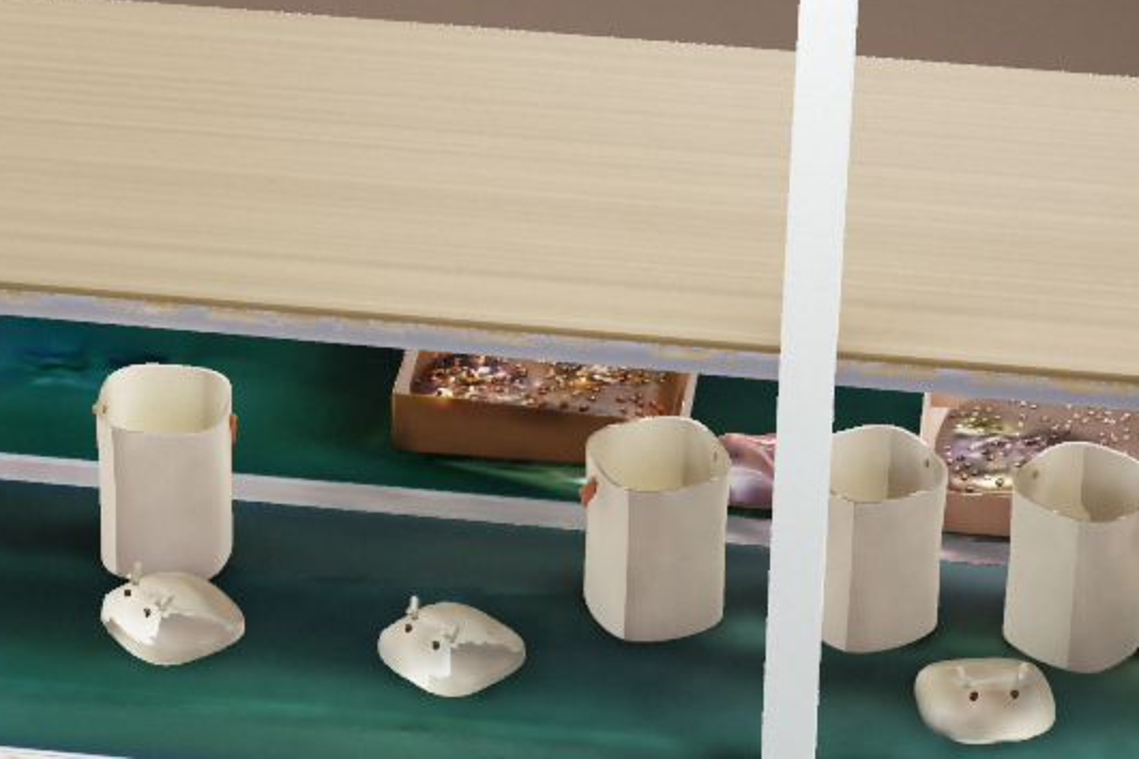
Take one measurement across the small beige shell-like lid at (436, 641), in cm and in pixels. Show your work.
Physical size ≈ 9.7 cm
Edge pixels: (396, 621), (505, 676)
Size in the image = sqrt((505 - 396)^2 + (676 - 621)^2) = 122 px
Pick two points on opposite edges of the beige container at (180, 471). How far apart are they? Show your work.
Physical size ≈ 10.5 cm
Edge pixels: (100, 471), (231, 471)
Size in the image = 231 - 100 = 131 px
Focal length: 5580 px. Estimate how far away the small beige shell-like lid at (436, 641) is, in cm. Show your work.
Depth = focal length * physical size / size in the image = 5580 * 9.7 / 122 = 443.7 cm
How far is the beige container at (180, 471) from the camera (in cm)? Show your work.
Depth = focal length * physical size / size in the image = 5580 * 10.5 / 131 = 447.3 cm
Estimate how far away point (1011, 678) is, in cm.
429.1
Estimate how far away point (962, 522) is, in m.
4.52
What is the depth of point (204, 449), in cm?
439.2
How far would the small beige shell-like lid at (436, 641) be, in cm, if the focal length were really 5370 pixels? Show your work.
Depth = focal length * physical size / size in the image = 5370 * 9.7 / 122 = 427.0 cm
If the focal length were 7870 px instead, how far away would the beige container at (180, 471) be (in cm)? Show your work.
Depth = focal length * physical size / size in the image = 7870 * 10.5 / 131 = 630.8 cm
